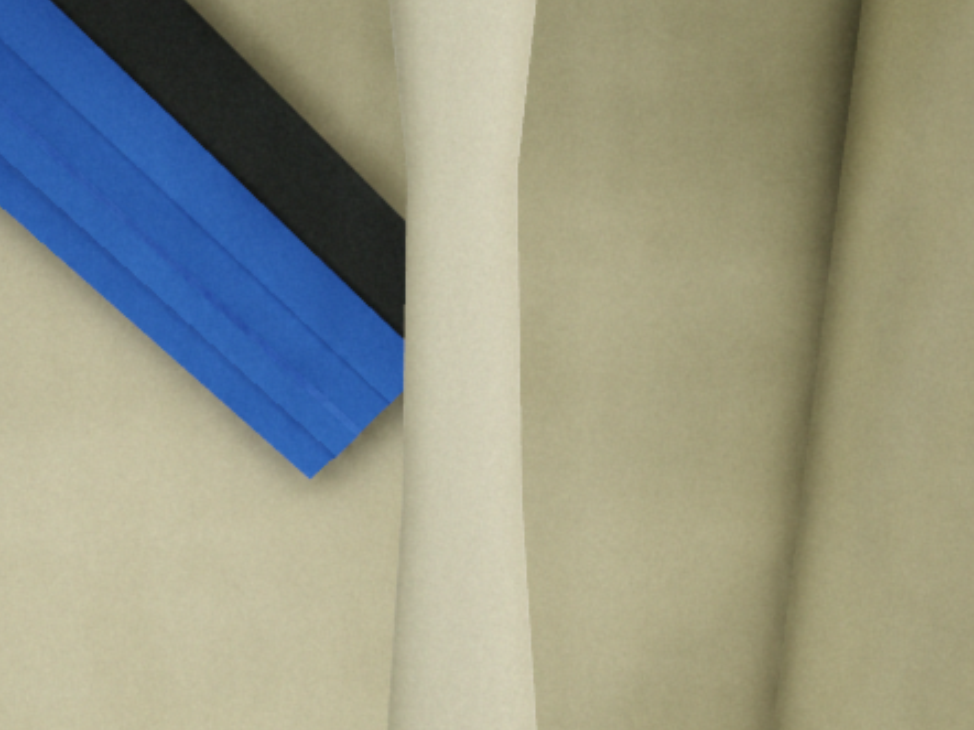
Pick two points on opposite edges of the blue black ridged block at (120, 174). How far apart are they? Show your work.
Actual size: about 4.2 cm
Edges: (53, 251), (233, 46)
Size in the image = sqrt((233 - 53)^2 + (251 - 46)^2) = 273 px
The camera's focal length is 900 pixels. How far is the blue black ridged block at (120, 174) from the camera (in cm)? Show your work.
Depth = focal length * actual size / size in the image = 900 * 4.2 / 273 = 13.8 cm
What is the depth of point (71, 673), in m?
0.169
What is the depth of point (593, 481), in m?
0.158
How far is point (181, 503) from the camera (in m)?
0.159
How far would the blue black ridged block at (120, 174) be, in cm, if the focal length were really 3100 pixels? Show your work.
Depth = focal length * actual size / size in the image = 3100 * 4.2 / 273 = 47.7 cm
